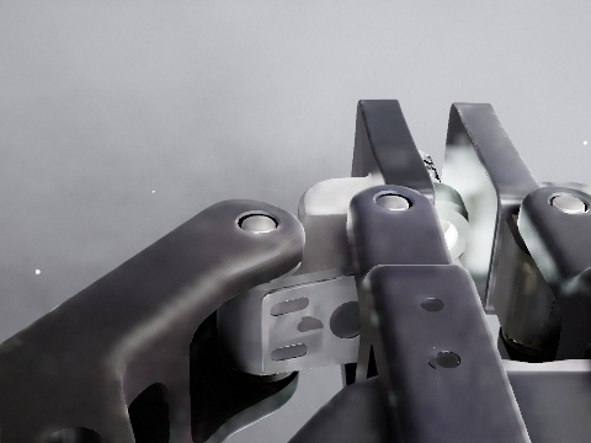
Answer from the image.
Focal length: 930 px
Q1. Let me know the depth of the point at <197, 201>.
A1. ~22.1 centimetres

Q2. The point at <472, 378> and the point at <325, 154>: which one is nearer to the camera?
A2. the point at <472, 378>

Q3. Measure the straight-line distance from the point at <197, 201> to the point at <235, 1>.
A3. ~4.7 centimetres

Q4. What's the distance to the point at <507, 26> from the camera position?
A4. ~21.9 centimetres

Q5. depth of the point at <235, 1>
A5. ~21.5 centimetres

Q6. Looking at this photo, what's the depth of the point at <175, 5>?
A6. ~21.5 centimetres

Q7. Say the depth of the point at <570, 255>.
A7. ~11.4 centimetres

Q8. What is the true 3D distance from the point at <472, 378> to the point at <325, 154>?
A8. ~13.8 centimetres

